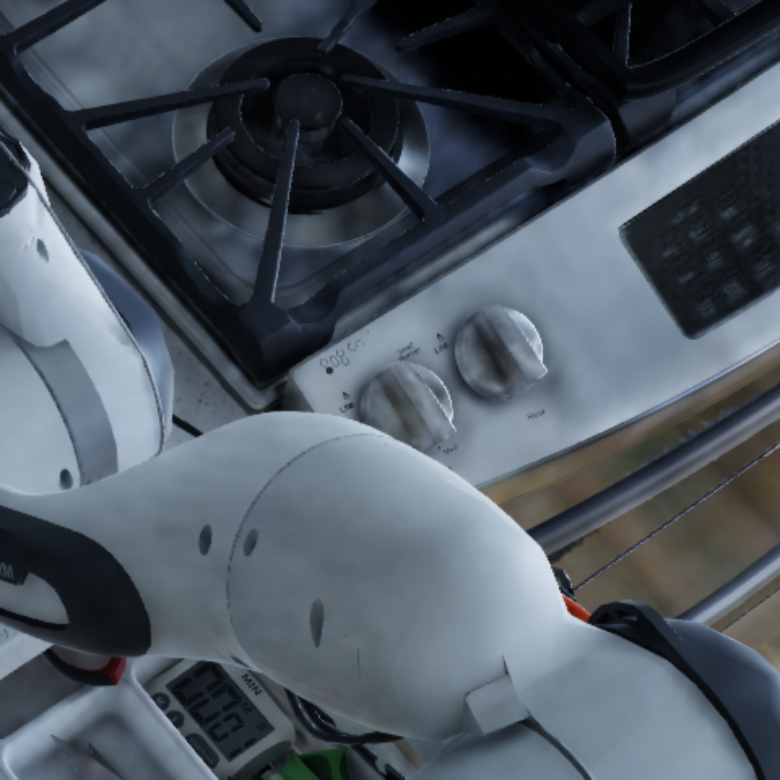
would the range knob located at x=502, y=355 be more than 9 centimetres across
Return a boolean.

false

